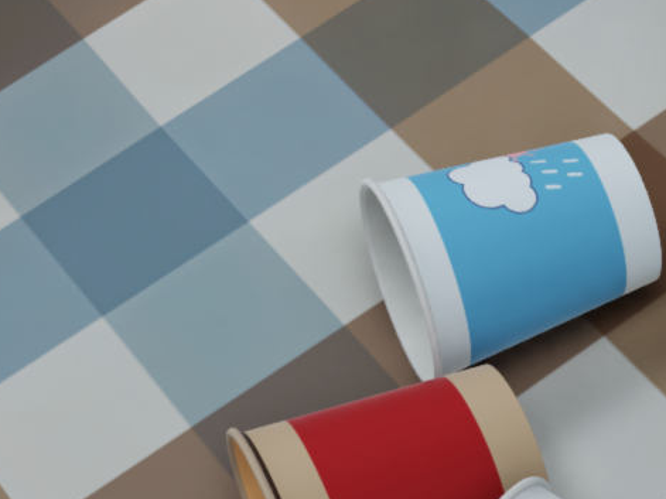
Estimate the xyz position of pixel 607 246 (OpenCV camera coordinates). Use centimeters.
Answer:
(8.7, -0.1, 70.2)

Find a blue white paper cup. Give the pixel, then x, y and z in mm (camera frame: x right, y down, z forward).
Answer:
(532, 272), at (62, 7, 696)

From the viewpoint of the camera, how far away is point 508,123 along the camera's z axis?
80.1 cm

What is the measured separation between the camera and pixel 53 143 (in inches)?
33.37

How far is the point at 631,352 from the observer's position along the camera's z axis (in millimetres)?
725

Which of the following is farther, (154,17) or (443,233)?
(154,17)

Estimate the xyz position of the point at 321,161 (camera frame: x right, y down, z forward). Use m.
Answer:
(-0.004, -0.032, 0.810)

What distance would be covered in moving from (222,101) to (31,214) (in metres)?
0.083

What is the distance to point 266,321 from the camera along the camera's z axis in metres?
0.769

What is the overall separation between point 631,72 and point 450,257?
0.490ft

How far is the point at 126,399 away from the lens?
0.761 m

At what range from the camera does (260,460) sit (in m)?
0.648

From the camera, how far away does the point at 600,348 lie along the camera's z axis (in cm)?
72.9

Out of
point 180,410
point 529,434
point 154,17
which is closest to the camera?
point 529,434

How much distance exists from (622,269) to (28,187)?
0.802 ft

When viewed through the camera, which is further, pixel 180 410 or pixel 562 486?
pixel 180 410

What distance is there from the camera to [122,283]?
79.5 cm

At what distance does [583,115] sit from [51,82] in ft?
0.699
